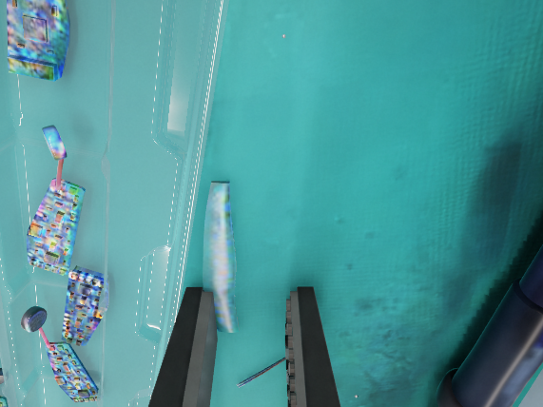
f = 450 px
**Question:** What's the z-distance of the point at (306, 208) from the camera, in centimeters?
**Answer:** Somewhere near 11.0 centimeters.

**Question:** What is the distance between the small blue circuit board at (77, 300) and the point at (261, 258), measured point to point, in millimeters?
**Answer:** Close to 52 millimeters.

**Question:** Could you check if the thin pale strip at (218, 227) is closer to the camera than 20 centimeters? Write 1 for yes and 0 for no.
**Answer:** 1

